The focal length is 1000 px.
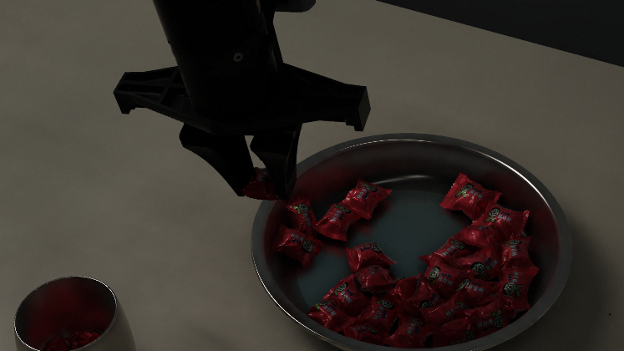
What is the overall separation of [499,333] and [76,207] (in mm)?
365

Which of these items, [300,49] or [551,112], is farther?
[300,49]

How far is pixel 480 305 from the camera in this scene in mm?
701

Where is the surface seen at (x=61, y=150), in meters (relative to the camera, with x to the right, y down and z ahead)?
(-0.219, -0.022, 0.877)

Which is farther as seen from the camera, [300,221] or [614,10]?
[614,10]

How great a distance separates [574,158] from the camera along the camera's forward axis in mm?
841

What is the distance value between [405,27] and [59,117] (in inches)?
13.71

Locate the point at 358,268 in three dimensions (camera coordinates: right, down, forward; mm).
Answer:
(34, 69, 736)

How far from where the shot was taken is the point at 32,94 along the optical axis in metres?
0.941

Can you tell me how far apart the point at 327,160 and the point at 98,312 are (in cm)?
22.6

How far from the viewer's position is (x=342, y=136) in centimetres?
87.6

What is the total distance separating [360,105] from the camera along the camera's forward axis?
1.938 feet

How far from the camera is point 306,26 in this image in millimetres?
1011

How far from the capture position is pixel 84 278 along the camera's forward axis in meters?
0.660

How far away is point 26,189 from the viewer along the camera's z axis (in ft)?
2.756

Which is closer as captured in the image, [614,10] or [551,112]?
[551,112]

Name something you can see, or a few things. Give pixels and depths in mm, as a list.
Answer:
- red candy [459,197]: 788 mm

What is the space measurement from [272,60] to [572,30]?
78.2 cm
